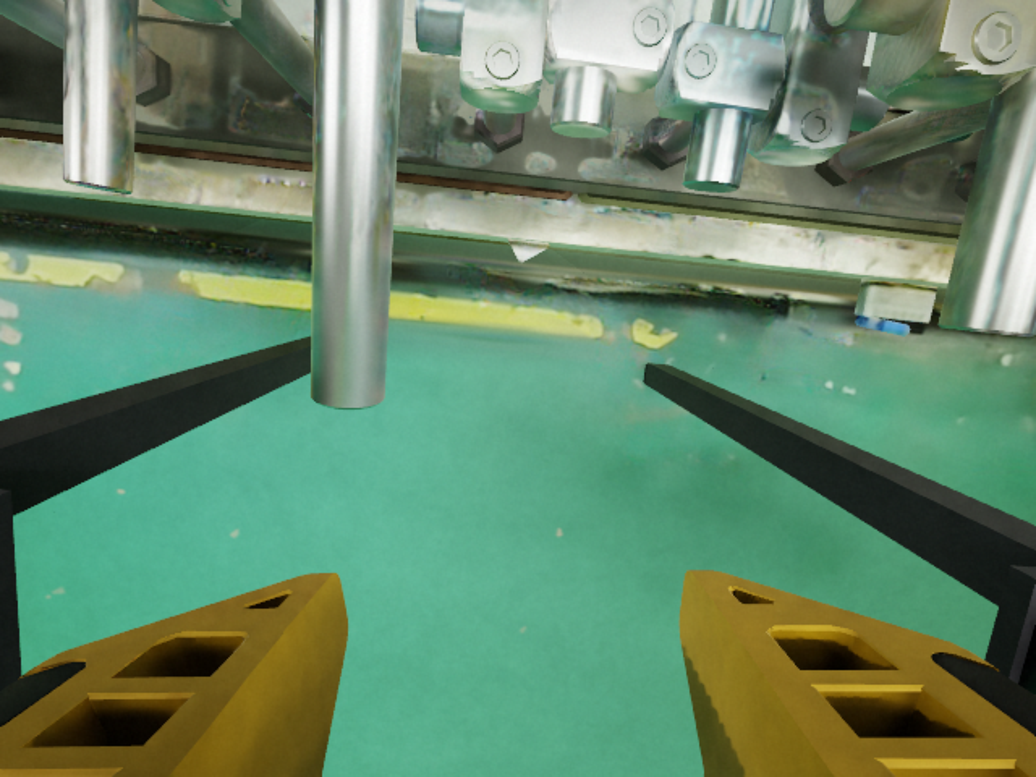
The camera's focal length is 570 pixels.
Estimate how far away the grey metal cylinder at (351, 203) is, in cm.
16.7
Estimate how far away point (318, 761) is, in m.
0.081
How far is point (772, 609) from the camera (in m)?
0.075
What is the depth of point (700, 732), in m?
0.085
